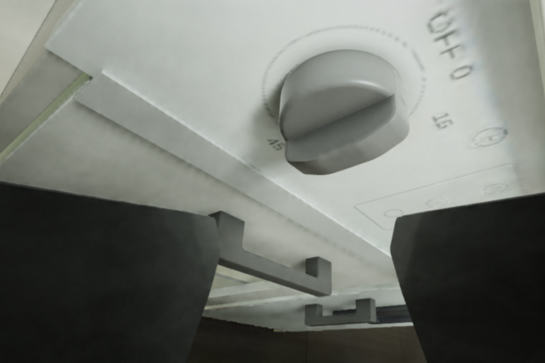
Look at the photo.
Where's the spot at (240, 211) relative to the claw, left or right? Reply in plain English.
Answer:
Left, as far as I can tell.
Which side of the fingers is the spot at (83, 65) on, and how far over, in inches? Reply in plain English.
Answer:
Looks like 2.7 in left.
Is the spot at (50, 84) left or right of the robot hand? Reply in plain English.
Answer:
Left, as far as I can tell.
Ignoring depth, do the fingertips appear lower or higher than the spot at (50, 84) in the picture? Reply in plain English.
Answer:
The fingertips are lower in the picture.
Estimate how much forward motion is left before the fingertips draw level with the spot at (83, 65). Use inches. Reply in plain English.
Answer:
Roughly 1.7 in ahead of the tips.
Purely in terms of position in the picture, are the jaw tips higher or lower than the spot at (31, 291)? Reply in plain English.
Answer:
In the picture, the jaw tips appear higher than the spot at (31, 291).
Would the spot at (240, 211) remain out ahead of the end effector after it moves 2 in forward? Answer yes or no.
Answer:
yes
